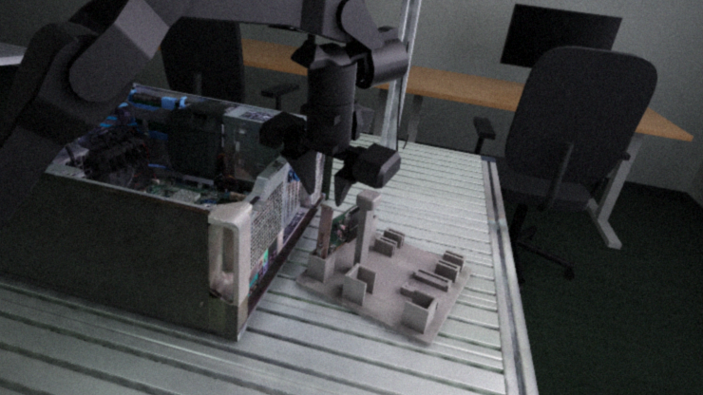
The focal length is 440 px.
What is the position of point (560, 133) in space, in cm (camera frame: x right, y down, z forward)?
(84.9, -26.0, 180.1)

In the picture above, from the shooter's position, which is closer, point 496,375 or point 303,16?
point 303,16

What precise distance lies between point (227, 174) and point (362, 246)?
13.51 inches

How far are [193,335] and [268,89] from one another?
179.7 cm

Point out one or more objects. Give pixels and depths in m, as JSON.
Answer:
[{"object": "grey parts holder tray", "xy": [385, 287], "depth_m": 0.674}, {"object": "expansion card", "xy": [331, 242], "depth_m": 0.694}]

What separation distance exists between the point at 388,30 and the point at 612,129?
1.574 metres

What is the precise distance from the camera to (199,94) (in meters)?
2.117

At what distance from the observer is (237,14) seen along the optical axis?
0.391 metres

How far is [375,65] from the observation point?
1.704ft

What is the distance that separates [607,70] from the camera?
5.371ft

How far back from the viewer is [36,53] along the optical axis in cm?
32.4

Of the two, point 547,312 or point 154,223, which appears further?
point 547,312

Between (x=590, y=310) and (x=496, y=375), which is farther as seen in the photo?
(x=590, y=310)

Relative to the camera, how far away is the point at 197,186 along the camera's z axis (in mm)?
853

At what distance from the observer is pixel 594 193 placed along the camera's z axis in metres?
2.125

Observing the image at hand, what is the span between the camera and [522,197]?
1.978 m

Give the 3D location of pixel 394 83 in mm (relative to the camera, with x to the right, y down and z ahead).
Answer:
(107, -285, 1100)

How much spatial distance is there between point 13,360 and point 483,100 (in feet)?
7.555
